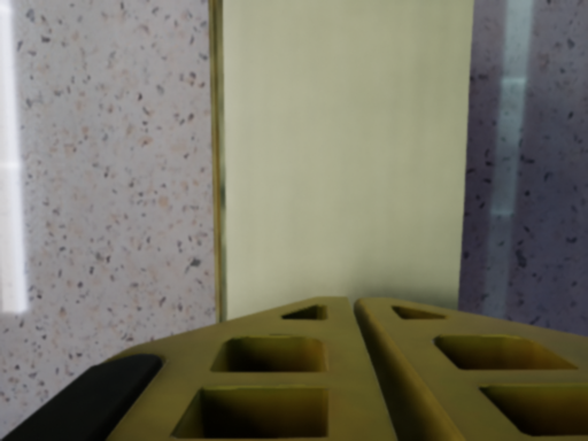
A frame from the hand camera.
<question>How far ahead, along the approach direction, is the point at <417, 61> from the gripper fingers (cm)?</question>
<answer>Around 1.7 cm</answer>
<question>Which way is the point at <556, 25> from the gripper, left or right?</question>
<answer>Right</answer>
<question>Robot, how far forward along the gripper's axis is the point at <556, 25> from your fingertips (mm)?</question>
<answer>Around 127 mm</answer>
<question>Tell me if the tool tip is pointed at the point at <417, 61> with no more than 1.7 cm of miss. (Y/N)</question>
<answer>N</answer>
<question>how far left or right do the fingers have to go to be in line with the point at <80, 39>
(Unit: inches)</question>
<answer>Left: 3.5 in</answer>
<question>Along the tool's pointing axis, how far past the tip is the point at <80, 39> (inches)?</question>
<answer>Around 5.0 in</answer>
